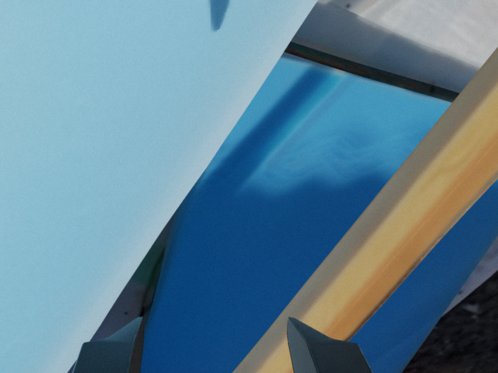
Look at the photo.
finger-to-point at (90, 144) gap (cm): 7
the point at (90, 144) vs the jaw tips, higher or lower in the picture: higher
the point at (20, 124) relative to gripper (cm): 6 left, 5 up and 2 forward
